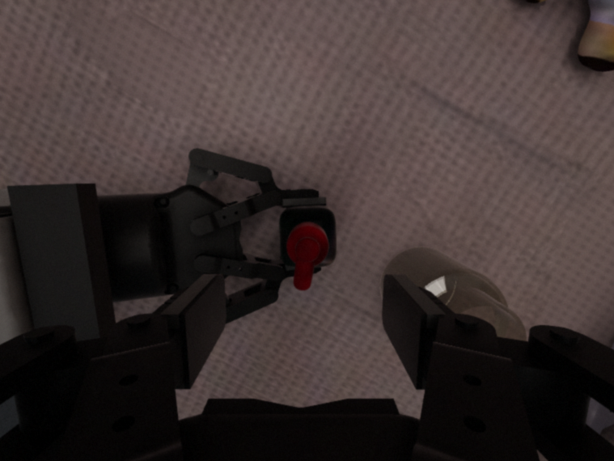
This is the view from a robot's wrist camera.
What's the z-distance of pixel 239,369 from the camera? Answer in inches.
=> 12.3 inches
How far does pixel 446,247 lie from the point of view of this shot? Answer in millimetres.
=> 290 millimetres
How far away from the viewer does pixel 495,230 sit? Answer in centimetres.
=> 28.7 centimetres
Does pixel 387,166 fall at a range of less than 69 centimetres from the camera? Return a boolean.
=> True
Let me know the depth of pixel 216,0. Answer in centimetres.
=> 25.4 centimetres
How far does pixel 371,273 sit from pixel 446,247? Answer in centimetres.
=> 7.5 centimetres
